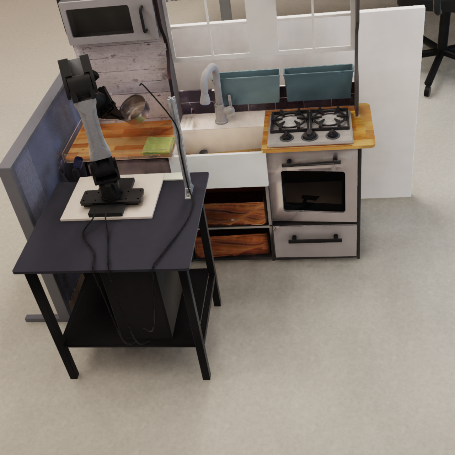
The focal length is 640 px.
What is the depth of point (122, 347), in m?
2.28
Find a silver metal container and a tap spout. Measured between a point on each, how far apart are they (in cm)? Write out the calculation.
Silver metal container: at (133, 113), depth ≈ 232.6 cm
Tap spout: at (207, 71), depth ≈ 216.7 cm
Gap across the image ≈ 30.1 cm
Depth gap = 232.6 - 216.7 = 15.9 cm
Distance = sqrt(gap across the image^2 + depth gap^2) = sqrt(30.1^2 + 15.9^2) = 34.0 cm
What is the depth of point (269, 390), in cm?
206.4
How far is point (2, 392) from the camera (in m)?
2.19
